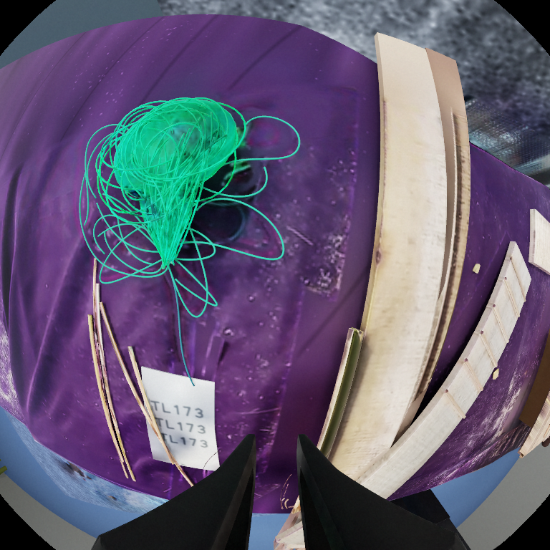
How far is the bamboo strip @ (355, 346) located from the white paper label @ (183, 435)? Give it in centimetres.
17.8 cm
So how far is the pale wooden board @ (445, 415) from the thin bamboo stick @ (160, 436)? Give it in centimetres.
28.0 cm
Camera-to-bamboo strip @ (355, 346) range? Give it in centimetres.
15.1 cm
What depth does the camera see the pale wooden board @ (445, 415) at? Give it in centimetres.
17.0 cm
Could you figure out which of the green cord coil @ (167, 136) and the thin bamboo stick @ (160, 436) is farther away?
the thin bamboo stick
Find the depth of the white paper label @ (183, 435). Give it in centimetres.
18.4 cm
Given point (244, 511) and point (542, 259), return the one closer to the camera.
point (244, 511)
Estimate the real-world distance between point (244, 511) and the green cord coil @ (167, 136). Give it in centimetres.
20.2 cm
